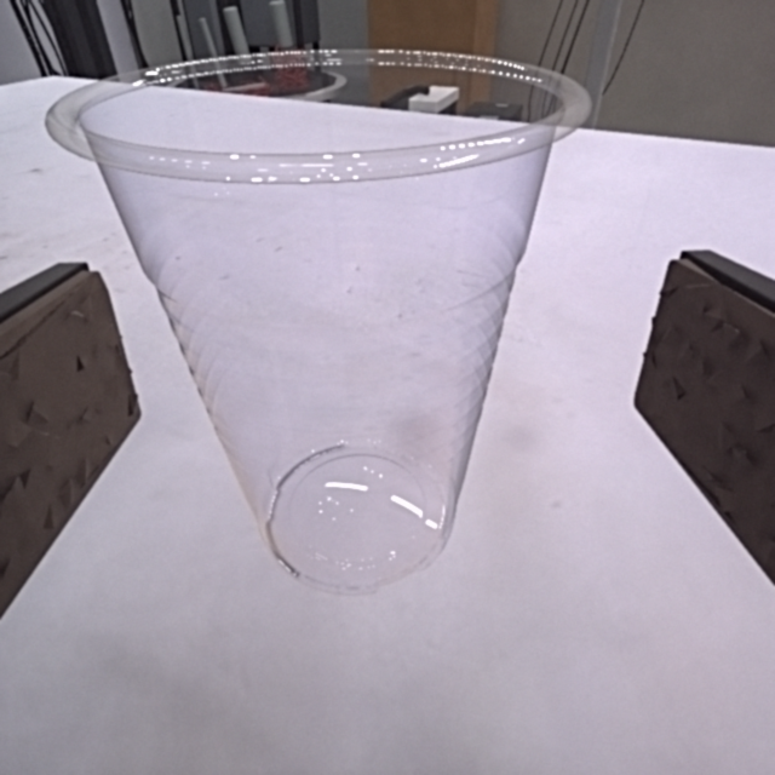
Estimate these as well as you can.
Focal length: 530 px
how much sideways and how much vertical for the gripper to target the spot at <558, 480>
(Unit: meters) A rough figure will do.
right 0.05 / down 0.06
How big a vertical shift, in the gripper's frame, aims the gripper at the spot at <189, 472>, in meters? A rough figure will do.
down 0.06
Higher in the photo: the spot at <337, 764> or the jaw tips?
the jaw tips
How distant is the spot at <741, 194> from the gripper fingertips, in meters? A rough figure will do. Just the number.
0.31
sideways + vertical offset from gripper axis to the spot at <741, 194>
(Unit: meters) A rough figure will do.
right 0.20 / down 0.02
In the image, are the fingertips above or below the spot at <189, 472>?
above
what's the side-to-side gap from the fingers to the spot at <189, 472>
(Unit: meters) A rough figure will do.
left 0.05
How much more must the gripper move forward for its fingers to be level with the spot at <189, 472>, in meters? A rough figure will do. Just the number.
0.04
